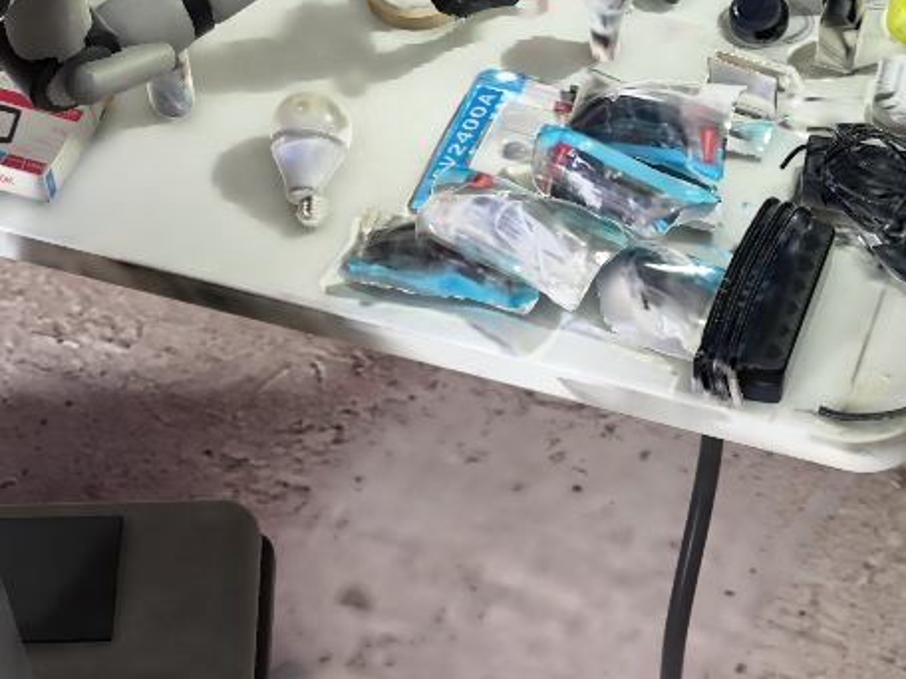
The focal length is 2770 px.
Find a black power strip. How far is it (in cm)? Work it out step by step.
Location: (781, 298)
Endpoints: (719, 287), (810, 321)
Apparent span = √((810 - 719)² + (321 - 287)²) = 97 px
True span ≈ 8.3 cm
Depth = focal length · true span / apparent span = 2770 · 8.3 / 97 = 237.0 cm
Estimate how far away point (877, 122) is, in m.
2.519
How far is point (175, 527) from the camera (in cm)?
287.4
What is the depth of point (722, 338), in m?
2.308
